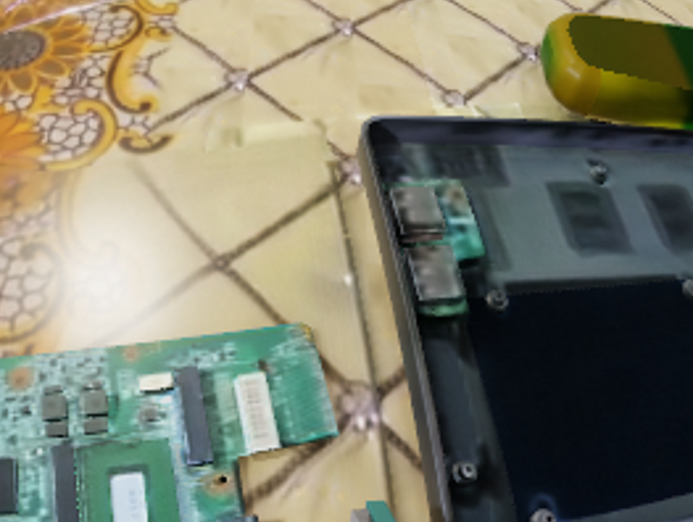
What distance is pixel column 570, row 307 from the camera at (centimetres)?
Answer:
It's roughly 19.9 centimetres from the lens.
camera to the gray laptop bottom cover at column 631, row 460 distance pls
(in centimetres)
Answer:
17.2 centimetres, roughly.
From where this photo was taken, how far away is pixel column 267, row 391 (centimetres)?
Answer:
It's about 20.1 centimetres away.
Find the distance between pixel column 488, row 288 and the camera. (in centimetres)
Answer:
19.8 centimetres or so.
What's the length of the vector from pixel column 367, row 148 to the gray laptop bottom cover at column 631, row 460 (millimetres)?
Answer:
The distance is about 122 millimetres.
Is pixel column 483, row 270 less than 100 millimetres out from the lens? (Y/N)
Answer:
N
